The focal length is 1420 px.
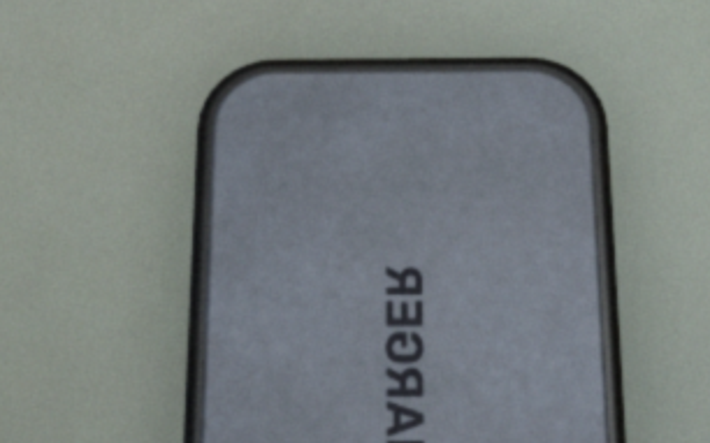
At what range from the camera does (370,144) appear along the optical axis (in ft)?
0.449

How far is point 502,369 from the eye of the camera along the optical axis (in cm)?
12.9

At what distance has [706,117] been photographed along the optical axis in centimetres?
17.0

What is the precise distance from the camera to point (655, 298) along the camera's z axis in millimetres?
162

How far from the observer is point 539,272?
0.433ft

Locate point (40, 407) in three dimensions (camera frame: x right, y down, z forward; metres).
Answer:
(-0.035, 0.021, 0.160)

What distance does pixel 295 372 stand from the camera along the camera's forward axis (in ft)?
0.425

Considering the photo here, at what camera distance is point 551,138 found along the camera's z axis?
0.137 m

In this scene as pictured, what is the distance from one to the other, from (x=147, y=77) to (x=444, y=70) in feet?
0.159

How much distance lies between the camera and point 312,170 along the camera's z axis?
13.6cm

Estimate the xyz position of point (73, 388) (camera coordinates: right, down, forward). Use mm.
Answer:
(-32, 19, 161)

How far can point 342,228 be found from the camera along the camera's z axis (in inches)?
5.28

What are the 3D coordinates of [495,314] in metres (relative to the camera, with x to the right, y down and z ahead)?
(0.013, 0.009, 0.131)
